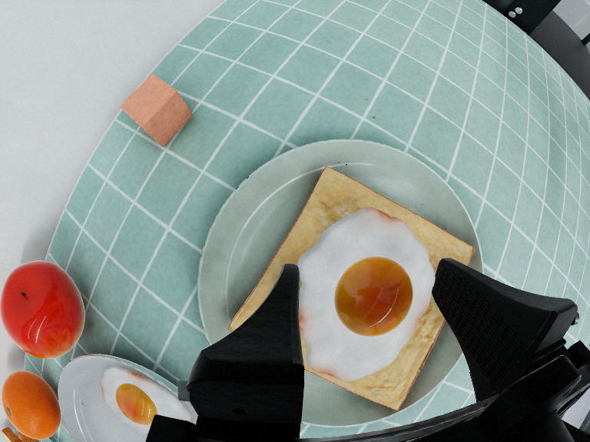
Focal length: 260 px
lens-to-point (x=421, y=14) distance ... 20.0 cm.
point (x=206, y=16) behind the fried egg seen at (x=140, y=412) (depth) ... 7.4 cm.
nearer to lens (the red fruit seen at (x=48, y=321) / point (x=117, y=291)) ... The red fruit seen at (x=48, y=321).
